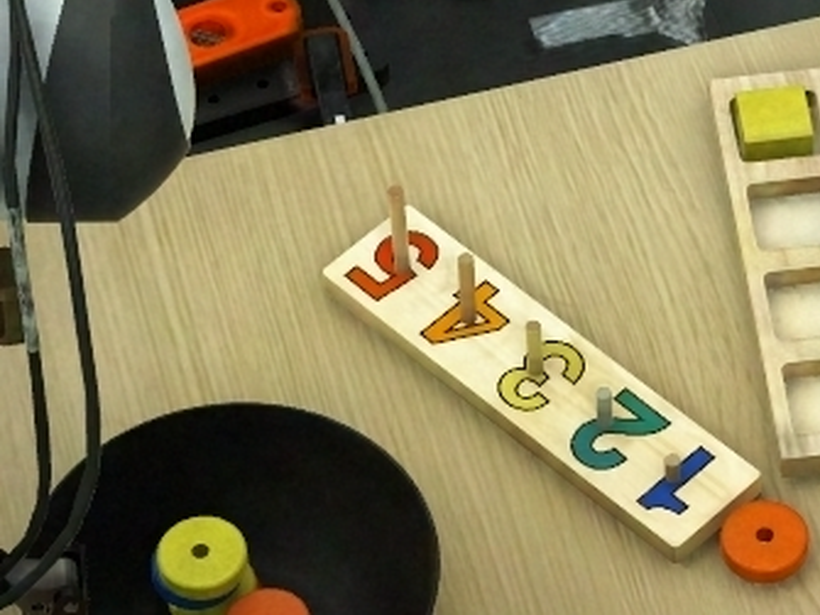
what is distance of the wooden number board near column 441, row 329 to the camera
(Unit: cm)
207 centimeters.
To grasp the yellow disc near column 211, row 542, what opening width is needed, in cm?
4 centimeters.
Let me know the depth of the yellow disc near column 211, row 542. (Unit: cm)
196 centimeters.
